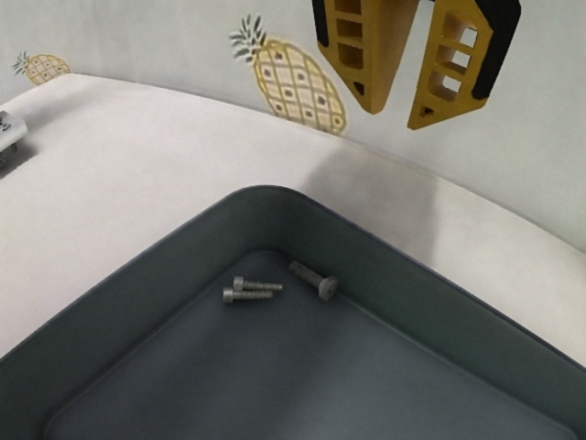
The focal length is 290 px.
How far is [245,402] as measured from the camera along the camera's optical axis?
10.2cm

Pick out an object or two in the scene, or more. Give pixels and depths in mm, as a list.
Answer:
- metal screw (322, 285): 137 mm

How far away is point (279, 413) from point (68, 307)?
0.092 meters

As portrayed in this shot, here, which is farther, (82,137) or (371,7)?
(82,137)

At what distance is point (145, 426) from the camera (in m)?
0.086

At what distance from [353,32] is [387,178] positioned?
0.153m

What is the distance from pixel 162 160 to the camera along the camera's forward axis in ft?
0.728

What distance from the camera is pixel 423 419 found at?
10.0 centimetres

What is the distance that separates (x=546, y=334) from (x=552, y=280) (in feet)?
0.207

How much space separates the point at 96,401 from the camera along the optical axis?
0.290ft

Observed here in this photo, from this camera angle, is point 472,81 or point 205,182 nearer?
point 472,81

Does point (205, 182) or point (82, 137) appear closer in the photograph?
point (205, 182)

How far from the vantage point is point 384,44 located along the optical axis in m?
0.095

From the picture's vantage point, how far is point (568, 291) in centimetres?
16.1

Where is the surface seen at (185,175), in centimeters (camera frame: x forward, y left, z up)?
(21.0, 8.3, 3.4)

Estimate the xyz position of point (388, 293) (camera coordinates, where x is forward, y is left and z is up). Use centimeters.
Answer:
(12.9, -4.5, -3.5)

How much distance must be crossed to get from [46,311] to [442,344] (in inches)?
8.28

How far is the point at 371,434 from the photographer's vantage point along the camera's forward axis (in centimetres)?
9.6
